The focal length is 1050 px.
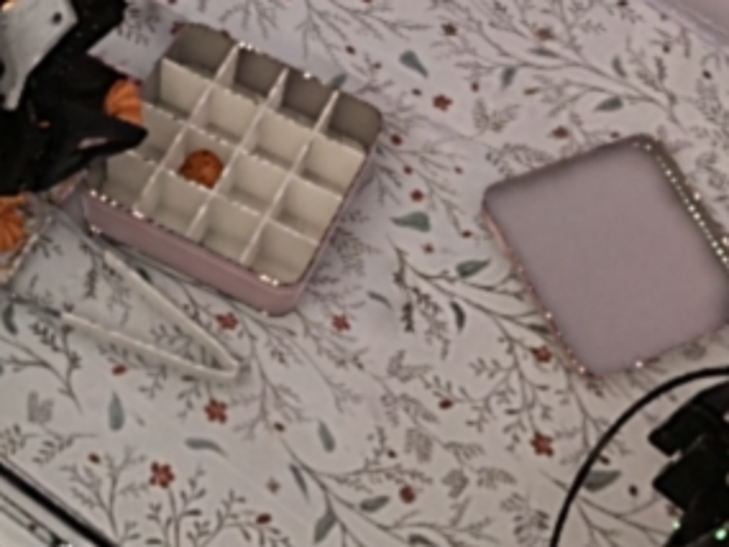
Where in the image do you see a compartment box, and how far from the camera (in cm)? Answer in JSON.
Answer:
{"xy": [269, 187], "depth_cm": 83.7}

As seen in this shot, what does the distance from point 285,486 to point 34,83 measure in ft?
1.080

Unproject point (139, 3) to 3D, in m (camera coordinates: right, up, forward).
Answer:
(-0.197, 0.233, 0.919)

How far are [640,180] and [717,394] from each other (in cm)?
30.5

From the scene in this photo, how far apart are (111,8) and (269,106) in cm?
26.5

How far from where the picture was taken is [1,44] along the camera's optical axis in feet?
2.014

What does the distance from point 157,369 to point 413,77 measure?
0.357m

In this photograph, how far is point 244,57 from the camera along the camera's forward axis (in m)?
0.869

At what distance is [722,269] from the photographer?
36.27 inches

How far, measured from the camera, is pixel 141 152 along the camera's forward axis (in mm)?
850

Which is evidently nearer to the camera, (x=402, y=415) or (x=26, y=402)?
(x=26, y=402)

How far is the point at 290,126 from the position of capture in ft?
2.751

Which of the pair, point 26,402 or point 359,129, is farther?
point 359,129

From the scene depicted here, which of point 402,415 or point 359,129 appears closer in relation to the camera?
point 402,415

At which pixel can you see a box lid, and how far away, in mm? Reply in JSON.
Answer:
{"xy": [630, 261], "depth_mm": 905}

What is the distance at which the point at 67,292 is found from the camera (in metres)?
0.784

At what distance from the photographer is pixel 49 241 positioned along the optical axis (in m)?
0.799

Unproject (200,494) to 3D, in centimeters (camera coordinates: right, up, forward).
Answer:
(-11.8, -15.9, 73.6)

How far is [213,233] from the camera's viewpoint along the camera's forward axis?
2.726ft
